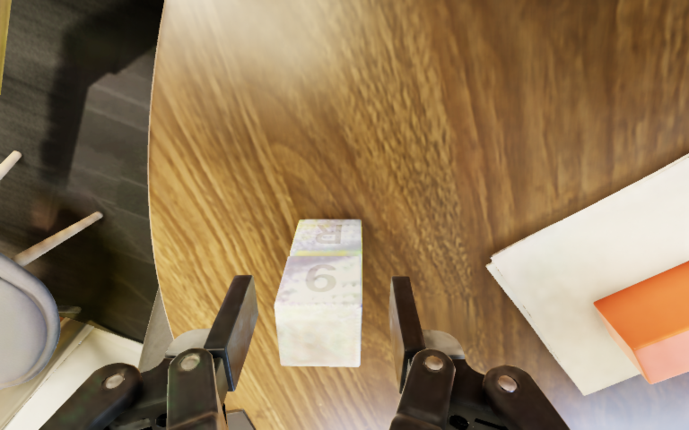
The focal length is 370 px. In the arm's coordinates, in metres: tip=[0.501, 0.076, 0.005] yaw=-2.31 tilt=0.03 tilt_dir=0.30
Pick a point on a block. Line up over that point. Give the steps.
Block: pixel (338, 239)
Where the gripper would land: (323, 281)
Gap right in the picture ≈ 0.006 m
Gap up in the picture ≈ 0.014 m
Picture right, in the arm's axes = (cos(yaw), sin(yaw)) = (cos(-2.31), sin(-2.31)) = (-0.674, -0.739)
Picture up, in the arm's axes = (-sin(yaw), cos(yaw)) = (0.739, -0.674)
Move = gap right * picture right + gap up * picture up = 0.006 * (-0.674, -0.739) + 0.014 * (0.739, -0.674) = (0.006, -0.014) m
New position = tip + move = (0.501, 0.076) + (0.006, -0.014) = (0.507, 0.062) m
Length of the move = sqrt(0.006^2 + (-0.014)^2) = 0.015 m
Lined up before the move (within 0.02 m)? 0.015 < 0.02, so yes
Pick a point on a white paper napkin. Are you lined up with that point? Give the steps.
White paper napkin: pixel (600, 267)
Where the gripper would land: (323, 281)
Gap right in the picture ≈ 0.133 m
Gap up in the picture ≈ -0.010 m (as if seen from straight overhead; perspective puts the point's pixel above the landing spot)
Picture right, in the arm's axes = (cos(yaw), sin(yaw)) = (cos(-2.31), sin(-2.31)) = (-0.674, -0.739)
Picture up, in the arm's axes = (-sin(yaw), cos(yaw)) = (0.739, -0.674)
Move = gap right * picture right + gap up * picture up = 0.133 * (-0.674, -0.739) + (-0.010) * (0.739, -0.674) = (-0.097, -0.092) m
New position = tip + move = (0.501, 0.076) + (-0.097, -0.092) = (0.404, -0.016) m
Length of the move = sqrt((-0.097)^2 + (-0.092)^2) = 0.134 m
Lined up (within 0.02 m)? 0.134 >= 0.02, so no
